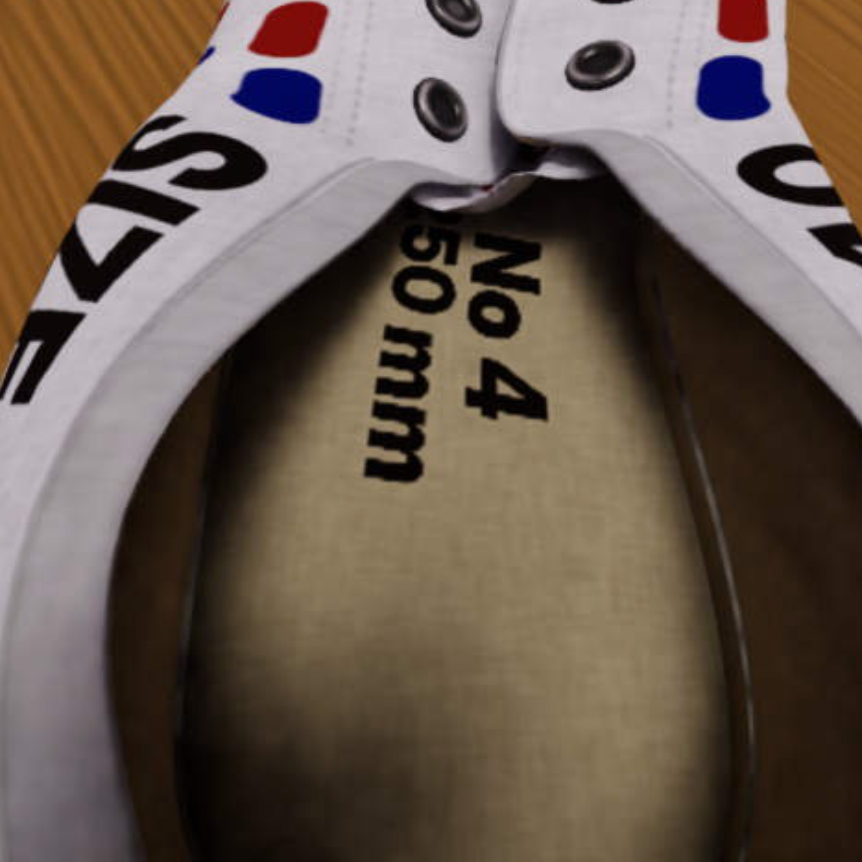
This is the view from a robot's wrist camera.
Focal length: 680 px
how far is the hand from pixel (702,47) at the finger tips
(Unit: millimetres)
I estimate 67 millimeters.
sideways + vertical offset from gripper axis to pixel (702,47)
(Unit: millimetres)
It's 28 millimeters to the right and 51 millimeters up.
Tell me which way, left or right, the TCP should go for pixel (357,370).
My answer: left.
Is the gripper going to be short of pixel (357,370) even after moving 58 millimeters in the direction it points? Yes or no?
No
